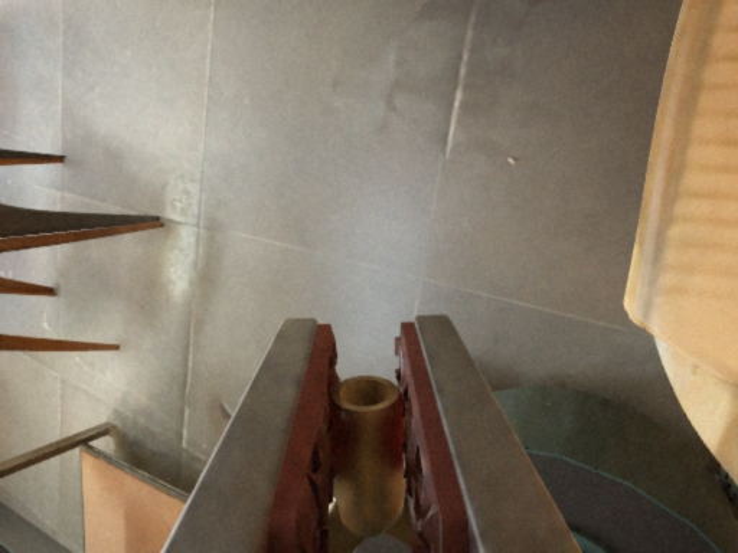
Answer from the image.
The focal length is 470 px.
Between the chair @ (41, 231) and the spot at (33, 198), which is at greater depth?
spot at (33, 198)
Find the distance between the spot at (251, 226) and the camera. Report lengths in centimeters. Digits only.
101.7
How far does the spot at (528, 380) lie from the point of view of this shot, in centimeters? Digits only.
76.0
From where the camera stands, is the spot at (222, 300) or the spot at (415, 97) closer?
spot at (415, 97)
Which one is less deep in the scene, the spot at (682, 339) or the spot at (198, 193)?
spot at (682, 339)
